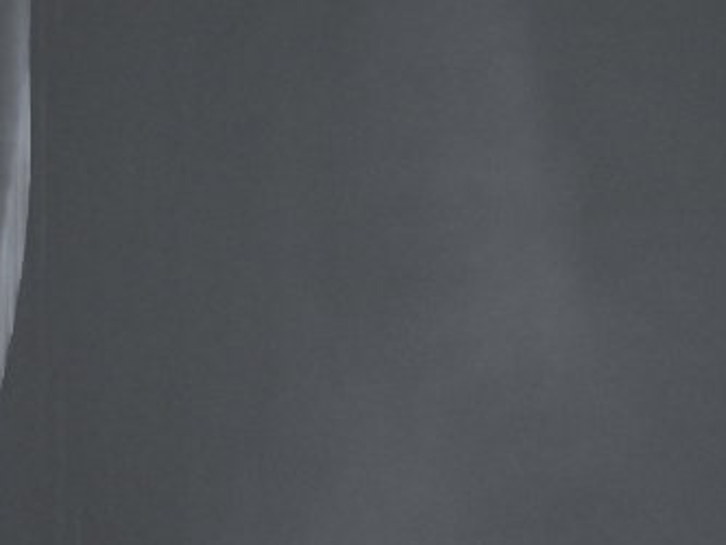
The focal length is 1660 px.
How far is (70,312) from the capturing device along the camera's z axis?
0.410 ft

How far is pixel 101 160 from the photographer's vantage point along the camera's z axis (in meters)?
0.123

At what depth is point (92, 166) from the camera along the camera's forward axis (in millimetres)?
123

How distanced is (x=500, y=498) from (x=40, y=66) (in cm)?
4.6

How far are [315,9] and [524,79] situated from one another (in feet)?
0.052

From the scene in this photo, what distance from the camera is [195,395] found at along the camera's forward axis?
0.412 feet

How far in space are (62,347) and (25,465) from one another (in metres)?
0.011

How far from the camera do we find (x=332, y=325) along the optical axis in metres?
0.124

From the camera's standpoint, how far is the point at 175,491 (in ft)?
0.417

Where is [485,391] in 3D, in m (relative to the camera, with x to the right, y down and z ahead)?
(0.009, 0.009, 0.124)

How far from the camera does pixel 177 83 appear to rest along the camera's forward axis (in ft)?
0.398

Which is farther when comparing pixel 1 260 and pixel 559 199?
pixel 559 199

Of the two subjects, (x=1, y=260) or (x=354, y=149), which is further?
(x=354, y=149)

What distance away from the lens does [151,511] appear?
0.419 ft

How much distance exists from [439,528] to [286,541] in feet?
0.038

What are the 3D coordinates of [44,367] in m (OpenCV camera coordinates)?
(-0.023, 0.007, 0.122)

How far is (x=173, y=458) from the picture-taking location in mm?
127

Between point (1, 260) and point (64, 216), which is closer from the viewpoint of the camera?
point (1, 260)

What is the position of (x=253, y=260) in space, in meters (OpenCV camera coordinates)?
(-0.008, -0.001, 0.123)
